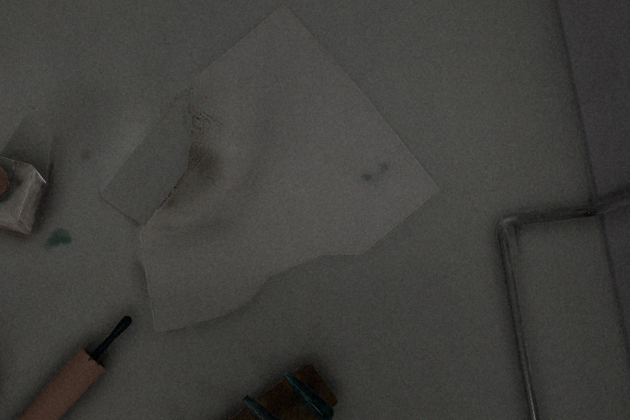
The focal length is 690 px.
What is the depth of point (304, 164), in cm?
34.4
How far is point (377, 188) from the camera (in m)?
0.34
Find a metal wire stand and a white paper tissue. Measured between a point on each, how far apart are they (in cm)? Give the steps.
Metal wire stand: pixel (529, 387), depth ≈ 33.3 cm
White paper tissue: pixel (270, 114), depth ≈ 34.8 cm
Offset across the image ≈ 18.3 cm
Depth offset = 34.8 - 33.3 = 1.5 cm
Total distance = sqrt(offset across the image^2 + depth offset^2) = sqrt(18.3^2 + 1.5^2) = 18.4 cm
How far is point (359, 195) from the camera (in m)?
0.34
